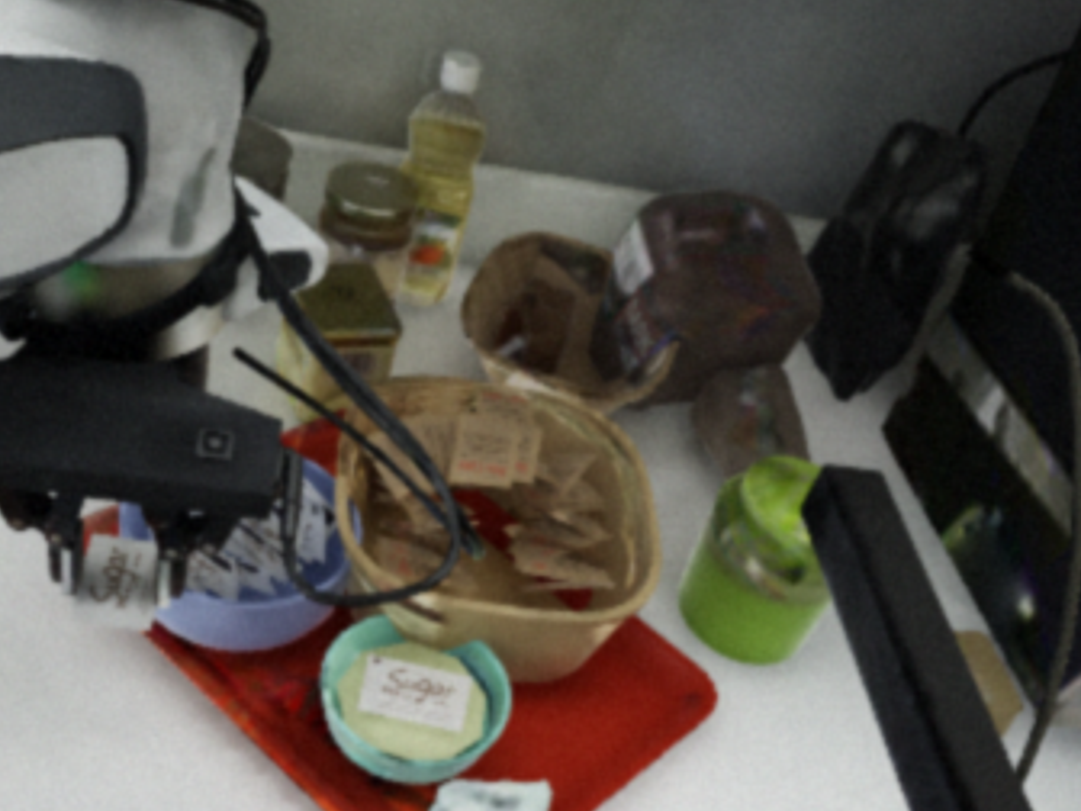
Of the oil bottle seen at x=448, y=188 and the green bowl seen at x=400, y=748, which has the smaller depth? the green bowl
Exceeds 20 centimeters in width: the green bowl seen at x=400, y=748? no
